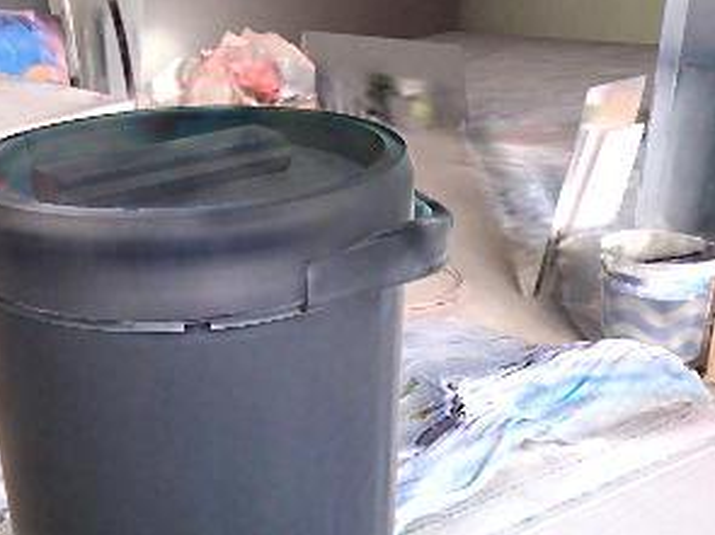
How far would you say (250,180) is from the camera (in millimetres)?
177

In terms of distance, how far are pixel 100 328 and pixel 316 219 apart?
41 mm

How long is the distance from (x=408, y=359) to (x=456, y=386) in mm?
63

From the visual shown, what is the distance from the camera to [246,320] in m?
0.141

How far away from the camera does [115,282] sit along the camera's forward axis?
13.3cm

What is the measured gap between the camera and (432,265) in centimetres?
17.1

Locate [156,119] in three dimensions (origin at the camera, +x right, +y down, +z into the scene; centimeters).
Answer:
(-5.2, -3.8, 21.1)

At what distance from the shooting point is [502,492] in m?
0.535

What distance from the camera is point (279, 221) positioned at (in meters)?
0.137

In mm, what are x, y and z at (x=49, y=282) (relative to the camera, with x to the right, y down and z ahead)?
(-52, 2, 135)

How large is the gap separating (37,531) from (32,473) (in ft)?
0.051

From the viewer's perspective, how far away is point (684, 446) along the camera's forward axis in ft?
1.942

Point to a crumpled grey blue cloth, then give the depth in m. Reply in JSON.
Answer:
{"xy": [505, 390], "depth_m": 0.619}

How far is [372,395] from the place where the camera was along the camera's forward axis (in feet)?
0.550

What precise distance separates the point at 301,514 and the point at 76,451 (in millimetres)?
45
